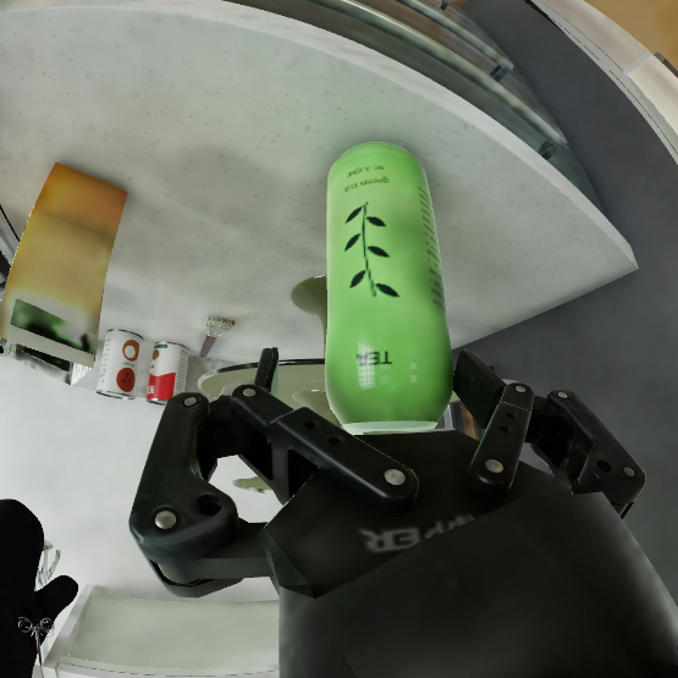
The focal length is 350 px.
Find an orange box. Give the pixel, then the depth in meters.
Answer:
(62, 246), 0.173 meters

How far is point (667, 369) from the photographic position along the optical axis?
0.265m

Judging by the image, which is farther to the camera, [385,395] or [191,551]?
[385,395]

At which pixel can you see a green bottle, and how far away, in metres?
(412, 341), 0.148 metres

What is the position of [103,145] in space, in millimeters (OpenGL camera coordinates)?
(-159, 133, -173)

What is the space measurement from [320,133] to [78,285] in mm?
185

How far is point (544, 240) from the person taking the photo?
284mm

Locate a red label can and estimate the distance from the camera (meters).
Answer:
(161,381), 0.553 meters

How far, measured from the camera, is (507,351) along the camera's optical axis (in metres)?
0.497

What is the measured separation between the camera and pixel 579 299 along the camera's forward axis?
1.276ft

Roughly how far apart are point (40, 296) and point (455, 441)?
23.7 centimetres

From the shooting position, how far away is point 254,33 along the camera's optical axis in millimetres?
120

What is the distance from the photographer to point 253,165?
0.697ft

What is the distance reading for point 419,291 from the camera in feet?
0.519

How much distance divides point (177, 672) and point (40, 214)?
51.8 centimetres

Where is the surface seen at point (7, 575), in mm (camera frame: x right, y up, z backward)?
(-374, -277, -196)

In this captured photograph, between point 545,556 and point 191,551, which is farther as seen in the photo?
point 191,551

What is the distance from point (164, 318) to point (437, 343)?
1.448 ft

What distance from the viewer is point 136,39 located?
0.108 m

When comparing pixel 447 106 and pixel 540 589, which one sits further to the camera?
pixel 447 106
